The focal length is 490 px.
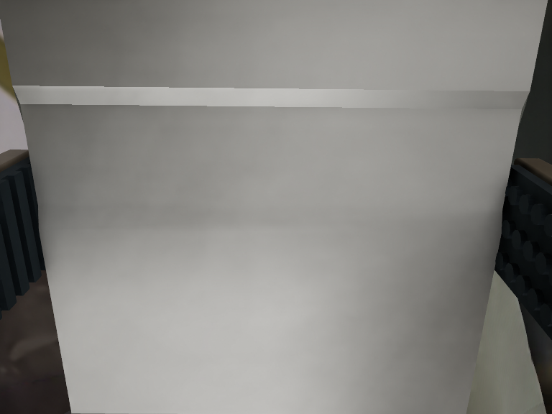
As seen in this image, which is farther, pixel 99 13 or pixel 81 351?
pixel 81 351

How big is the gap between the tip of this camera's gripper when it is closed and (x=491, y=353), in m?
0.115

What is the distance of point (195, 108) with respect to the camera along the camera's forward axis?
77mm

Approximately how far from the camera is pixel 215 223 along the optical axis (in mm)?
83

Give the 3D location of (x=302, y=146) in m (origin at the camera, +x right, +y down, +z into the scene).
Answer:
(0.004, -0.010, 0.079)

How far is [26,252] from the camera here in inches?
3.15

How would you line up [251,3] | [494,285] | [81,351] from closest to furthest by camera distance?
[251,3] → [81,351] → [494,285]

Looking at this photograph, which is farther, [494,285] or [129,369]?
[494,285]

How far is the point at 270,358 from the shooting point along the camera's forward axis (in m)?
0.093

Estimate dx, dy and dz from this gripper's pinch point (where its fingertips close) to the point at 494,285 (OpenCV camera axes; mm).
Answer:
(78, 33, 72)

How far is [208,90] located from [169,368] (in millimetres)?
53

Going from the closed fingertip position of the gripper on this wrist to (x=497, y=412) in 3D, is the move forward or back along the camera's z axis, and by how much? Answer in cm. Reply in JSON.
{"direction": "forward", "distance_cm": 6.7}

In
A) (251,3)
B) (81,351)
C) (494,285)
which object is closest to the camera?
(251,3)

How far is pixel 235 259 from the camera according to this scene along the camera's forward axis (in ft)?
0.279

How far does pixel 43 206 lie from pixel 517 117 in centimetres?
7.9

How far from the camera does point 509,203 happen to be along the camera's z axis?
81 millimetres

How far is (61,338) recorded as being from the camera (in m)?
0.091

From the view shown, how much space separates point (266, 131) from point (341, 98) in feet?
0.043

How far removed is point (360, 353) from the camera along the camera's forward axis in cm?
9.3

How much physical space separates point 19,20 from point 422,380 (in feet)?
0.304

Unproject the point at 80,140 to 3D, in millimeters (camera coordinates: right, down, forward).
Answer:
(-32, -11, 79)

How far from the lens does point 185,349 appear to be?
0.092 metres

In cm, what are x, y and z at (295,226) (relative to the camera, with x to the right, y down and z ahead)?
(0.3, 0.3, 8.3)

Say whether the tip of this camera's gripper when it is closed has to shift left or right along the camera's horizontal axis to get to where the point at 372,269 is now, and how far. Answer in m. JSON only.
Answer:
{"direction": "right", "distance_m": 0.017}

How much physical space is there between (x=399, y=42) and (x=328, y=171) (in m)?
0.023

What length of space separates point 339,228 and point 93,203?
0.042 metres
